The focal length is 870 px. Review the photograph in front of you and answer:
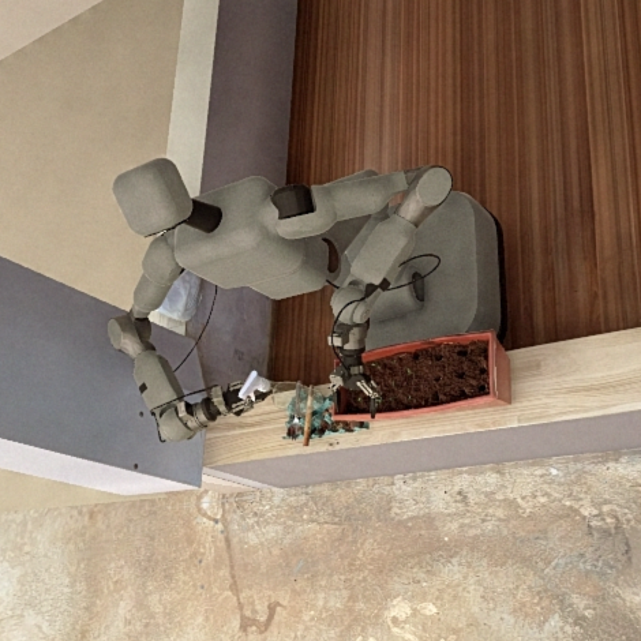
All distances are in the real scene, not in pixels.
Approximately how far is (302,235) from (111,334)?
0.768 metres

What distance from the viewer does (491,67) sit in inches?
132.30

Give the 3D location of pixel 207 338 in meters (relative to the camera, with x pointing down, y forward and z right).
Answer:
(0.069, 3.247, -0.423)

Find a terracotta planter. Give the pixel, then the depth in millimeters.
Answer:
(498,352), 2235 millimeters

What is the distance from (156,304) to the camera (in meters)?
2.448

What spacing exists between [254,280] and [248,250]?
0.180 meters

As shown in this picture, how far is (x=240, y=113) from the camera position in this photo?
12.029 ft

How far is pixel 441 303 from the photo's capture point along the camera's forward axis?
110.28 inches

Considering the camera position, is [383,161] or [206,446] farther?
[383,161]

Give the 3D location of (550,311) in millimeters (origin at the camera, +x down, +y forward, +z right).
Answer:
(-29, 2872, 759)

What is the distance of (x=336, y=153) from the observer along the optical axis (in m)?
3.706

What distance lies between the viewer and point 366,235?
2.755 meters

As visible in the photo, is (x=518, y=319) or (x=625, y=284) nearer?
(x=625, y=284)

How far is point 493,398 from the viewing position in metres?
2.148

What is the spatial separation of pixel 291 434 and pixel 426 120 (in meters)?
1.497

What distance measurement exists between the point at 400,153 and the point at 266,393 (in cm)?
155.1

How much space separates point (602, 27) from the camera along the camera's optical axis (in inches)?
122.96

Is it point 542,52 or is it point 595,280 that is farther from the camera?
point 542,52
